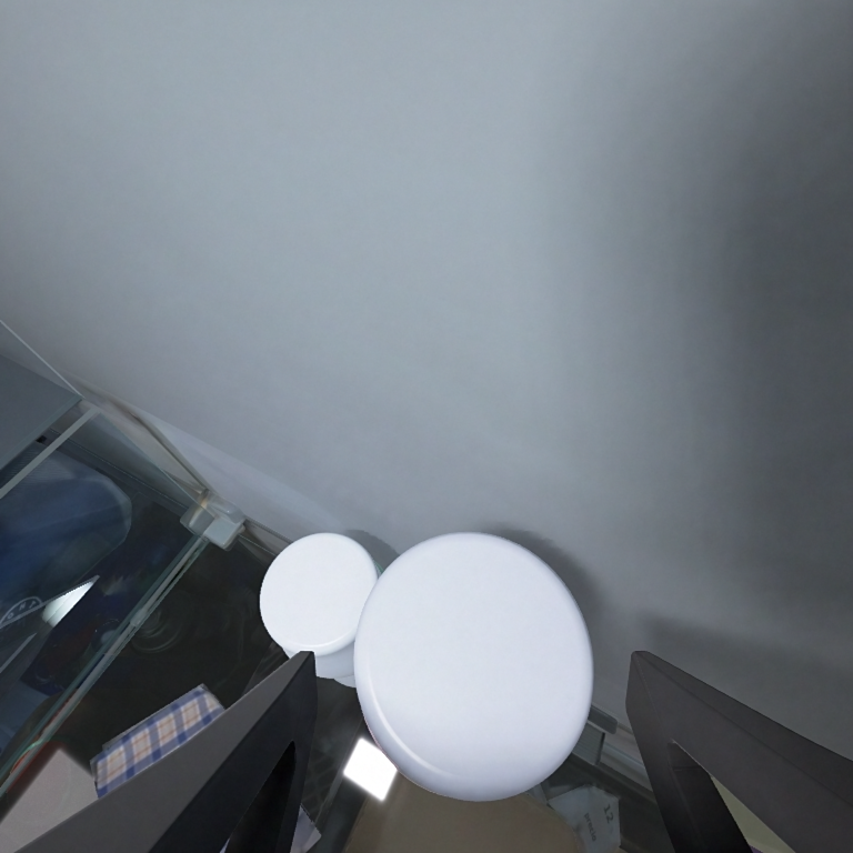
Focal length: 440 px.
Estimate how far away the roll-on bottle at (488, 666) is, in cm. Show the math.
Real size ≈ 4.4 cm
Edges: (354, 666), (594, 666)
Size in pixels = 594 - 354 = 240 px
Depth = focal length × real size / size in pixels = 440 × 4.4 / 240 = 8.1 cm
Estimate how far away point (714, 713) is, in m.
0.06
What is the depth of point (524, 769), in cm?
7.3
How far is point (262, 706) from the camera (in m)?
0.06
